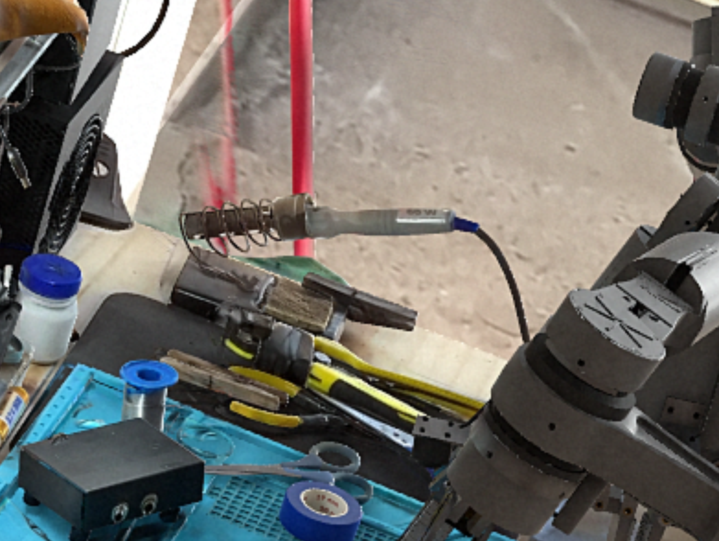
In this picture, how far from the camera is the surface at 710,46? No need to be exact. Don't use digits.
Answer: Ten feet
From the camera, how far is the solder spool at 144,376? No need to be exact. Don't use digits.
Answer: Nine feet
how much further is the surface at 11,407 than the surface at 589,356 from the cam
No need to be exact. Don't use digits.
Answer: Two feet
